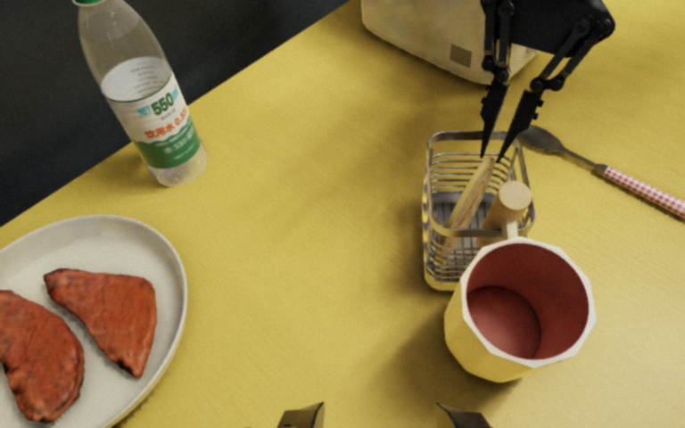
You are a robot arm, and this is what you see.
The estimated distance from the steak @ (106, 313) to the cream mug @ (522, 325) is 35.1cm.
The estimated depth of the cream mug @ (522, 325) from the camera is 39.5cm.
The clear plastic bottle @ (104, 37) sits 39.6cm from the camera.
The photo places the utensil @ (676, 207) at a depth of 46.7cm.
